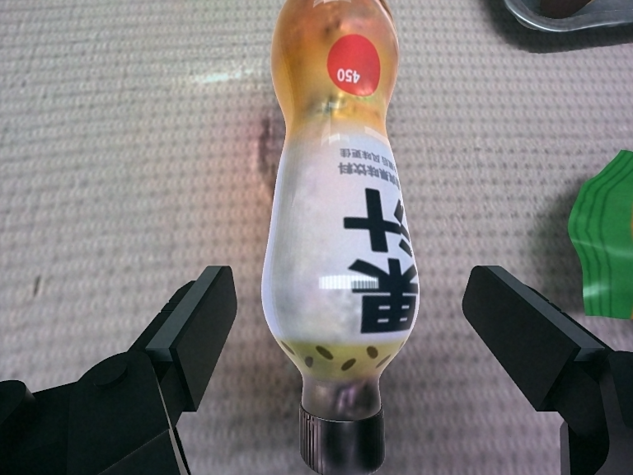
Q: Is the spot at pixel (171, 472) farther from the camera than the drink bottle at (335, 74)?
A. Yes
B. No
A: B.
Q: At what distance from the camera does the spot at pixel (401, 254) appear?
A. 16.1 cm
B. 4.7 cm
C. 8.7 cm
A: C.
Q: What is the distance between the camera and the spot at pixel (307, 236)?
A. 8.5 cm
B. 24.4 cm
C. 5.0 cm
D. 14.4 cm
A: A.
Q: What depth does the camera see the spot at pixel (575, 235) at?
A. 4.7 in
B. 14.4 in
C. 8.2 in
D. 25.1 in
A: A.
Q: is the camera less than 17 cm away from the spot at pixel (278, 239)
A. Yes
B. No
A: A.
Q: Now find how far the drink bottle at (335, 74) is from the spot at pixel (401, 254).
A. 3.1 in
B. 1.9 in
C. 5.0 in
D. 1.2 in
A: A.
